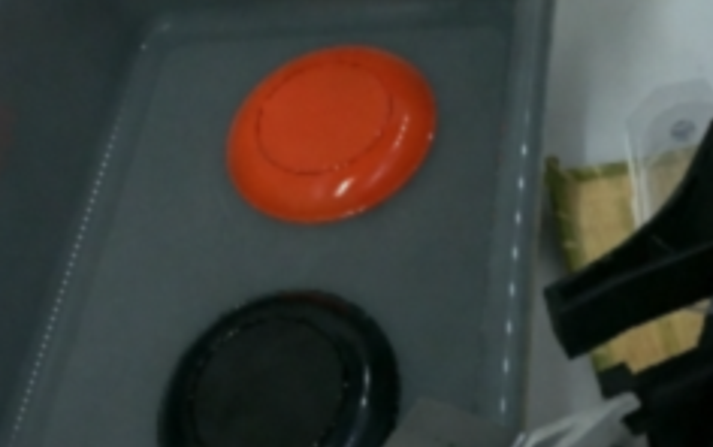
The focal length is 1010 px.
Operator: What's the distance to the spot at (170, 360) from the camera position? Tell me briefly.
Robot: Somewhere near 65.3 centimeters.
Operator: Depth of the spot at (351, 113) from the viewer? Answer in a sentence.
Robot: I'd estimate 69.7 centimeters.
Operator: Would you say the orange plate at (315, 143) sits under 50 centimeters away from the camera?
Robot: no
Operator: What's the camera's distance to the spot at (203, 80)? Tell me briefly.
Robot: 77.8 centimeters, roughly.
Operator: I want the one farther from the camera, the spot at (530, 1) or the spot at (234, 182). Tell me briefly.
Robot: Farther: the spot at (234, 182)
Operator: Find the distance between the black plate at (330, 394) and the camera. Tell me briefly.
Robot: Roughly 58.8 centimeters.
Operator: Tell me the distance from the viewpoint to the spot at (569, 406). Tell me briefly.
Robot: 56.8 centimeters.
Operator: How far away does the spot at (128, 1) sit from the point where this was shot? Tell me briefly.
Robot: Estimated at 79.4 centimeters.
